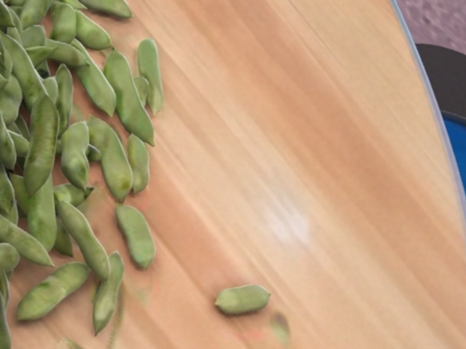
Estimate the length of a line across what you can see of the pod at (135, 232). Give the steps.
Real span ≈ 3.1 cm
Edge pixels: (124, 204), (149, 264)
Apparent span = sqrt((149 - 124)^2 + (264 - 204)^2) = 65 px
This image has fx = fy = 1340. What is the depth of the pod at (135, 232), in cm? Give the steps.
Depth = focal length * real span / apparent span = 1340 * 3.1 / 65 = 63.9 cm
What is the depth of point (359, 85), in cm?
75.8
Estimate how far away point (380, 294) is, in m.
0.681
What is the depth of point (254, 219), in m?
0.662
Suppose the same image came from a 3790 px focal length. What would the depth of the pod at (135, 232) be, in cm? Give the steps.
Depth = focal length * real span / apparent span = 3790 * 3.1 / 65 = 180.8 cm
